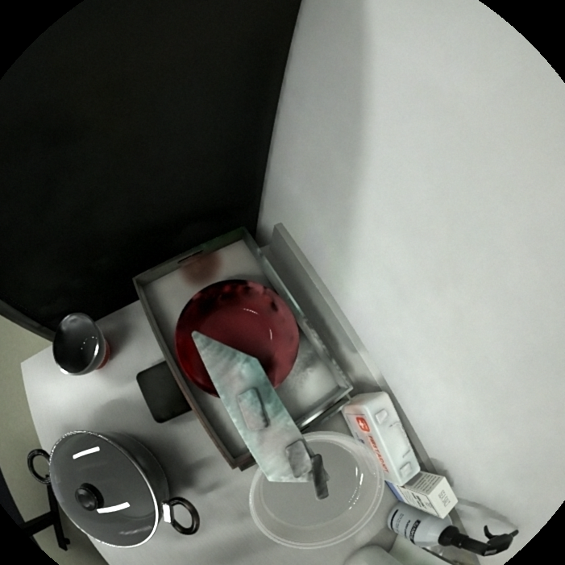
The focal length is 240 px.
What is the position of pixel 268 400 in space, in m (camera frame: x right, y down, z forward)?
(-0.022, 0.189, 0.359)

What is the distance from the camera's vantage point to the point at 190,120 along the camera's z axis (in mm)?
297

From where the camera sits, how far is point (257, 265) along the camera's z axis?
0.526m

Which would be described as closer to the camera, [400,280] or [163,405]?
[400,280]

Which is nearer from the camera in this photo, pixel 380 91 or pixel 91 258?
pixel 380 91

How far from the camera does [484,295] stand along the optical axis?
196 millimetres

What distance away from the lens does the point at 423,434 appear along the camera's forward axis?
35.3cm

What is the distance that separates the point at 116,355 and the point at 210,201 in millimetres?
400

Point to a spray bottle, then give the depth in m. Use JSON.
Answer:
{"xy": [405, 523], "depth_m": 0.289}

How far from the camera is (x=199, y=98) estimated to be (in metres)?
0.272

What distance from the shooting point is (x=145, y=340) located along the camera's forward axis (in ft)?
1.531

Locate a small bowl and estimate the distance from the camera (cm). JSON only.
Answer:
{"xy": [80, 359], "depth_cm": 38.9}

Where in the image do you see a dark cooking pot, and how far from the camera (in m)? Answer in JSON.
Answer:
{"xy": [166, 505], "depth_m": 0.246}

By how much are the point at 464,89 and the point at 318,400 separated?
51.1 centimetres

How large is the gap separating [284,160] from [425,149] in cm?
29.2

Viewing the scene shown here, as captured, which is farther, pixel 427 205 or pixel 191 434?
pixel 191 434

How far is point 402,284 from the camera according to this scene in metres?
0.305

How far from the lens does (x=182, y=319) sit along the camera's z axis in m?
0.395

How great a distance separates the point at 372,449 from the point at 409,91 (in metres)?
0.562

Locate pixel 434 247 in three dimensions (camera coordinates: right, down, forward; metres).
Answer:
(0.173, -0.042, 0.239)
